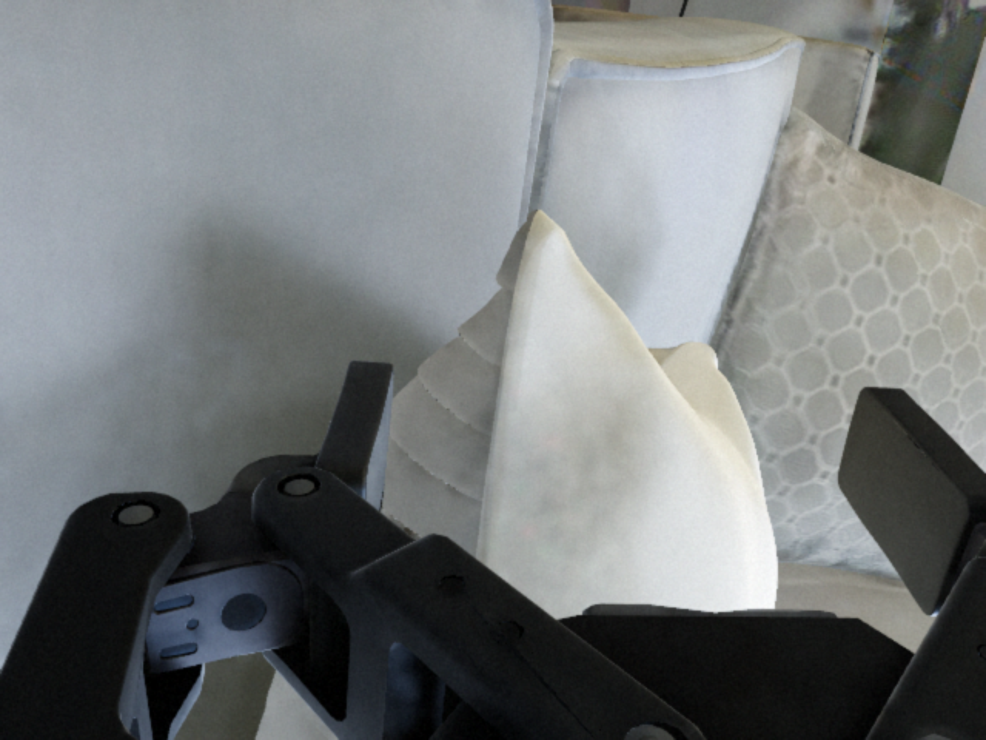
The planar move that aligns the end effector with the spot at pixel 715,403 is 3.9 inches to the right and 5.7 inches down.
Lining my fingers up with the spot at pixel 769,565 takes a sideways move of 3.5 inches to the right.
The gripper's remaining advance to be level with the spot at pixel 769,565 is 5.0 inches.
Measured in the wrist cam image, the spot at pixel 769,565's vertical distance from the end effector's aim line is 5.8 inches down.
Ignoring sideways offset, the spot at pixel 715,403 is ahead of the fingertips along the approach axis by 9.9 inches.
